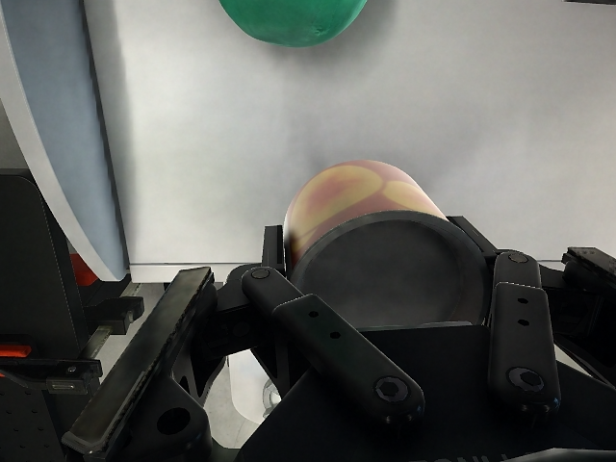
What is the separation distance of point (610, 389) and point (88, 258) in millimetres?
203

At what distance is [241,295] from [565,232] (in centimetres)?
20.1

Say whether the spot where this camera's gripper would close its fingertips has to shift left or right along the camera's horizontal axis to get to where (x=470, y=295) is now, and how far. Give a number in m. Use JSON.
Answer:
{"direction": "right", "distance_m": 0.031}

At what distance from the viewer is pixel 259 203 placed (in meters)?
0.216

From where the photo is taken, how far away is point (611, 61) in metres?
0.197

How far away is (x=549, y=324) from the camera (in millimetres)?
91

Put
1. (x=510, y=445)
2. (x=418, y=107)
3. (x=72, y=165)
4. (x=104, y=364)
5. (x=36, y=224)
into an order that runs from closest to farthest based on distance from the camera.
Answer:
(x=510, y=445) < (x=72, y=165) < (x=418, y=107) < (x=36, y=224) < (x=104, y=364)

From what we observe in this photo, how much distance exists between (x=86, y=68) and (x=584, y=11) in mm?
227

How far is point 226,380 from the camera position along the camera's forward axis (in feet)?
4.402

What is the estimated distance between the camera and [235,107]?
7.72 inches

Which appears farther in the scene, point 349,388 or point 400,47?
point 400,47

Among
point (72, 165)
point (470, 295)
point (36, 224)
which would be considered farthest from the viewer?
point (36, 224)

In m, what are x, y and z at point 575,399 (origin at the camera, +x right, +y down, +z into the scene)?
(0.052, 0.033, 0.080)

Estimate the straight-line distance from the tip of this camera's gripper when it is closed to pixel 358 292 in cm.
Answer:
4.3

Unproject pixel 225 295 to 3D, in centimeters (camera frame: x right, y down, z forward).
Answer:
(-2.4, 1.9, 12.2)

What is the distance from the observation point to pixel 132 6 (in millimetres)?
177

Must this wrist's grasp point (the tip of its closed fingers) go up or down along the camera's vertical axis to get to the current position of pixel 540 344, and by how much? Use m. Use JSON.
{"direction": "down", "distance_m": 0.022}

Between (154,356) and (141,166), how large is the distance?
143 mm

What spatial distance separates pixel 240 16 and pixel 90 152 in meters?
0.098

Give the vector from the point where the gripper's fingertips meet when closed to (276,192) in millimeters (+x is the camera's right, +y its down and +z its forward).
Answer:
(-38, -22, 40)

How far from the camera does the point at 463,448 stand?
2.78 inches

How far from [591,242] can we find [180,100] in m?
0.237

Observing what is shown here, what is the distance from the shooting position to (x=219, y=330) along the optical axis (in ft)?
0.379

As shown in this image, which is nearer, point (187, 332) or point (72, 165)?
point (187, 332)

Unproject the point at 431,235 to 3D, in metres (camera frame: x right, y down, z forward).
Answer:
(0.039, 0.001, 0.129)

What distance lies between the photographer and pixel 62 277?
0.372 metres

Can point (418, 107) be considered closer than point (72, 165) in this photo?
No
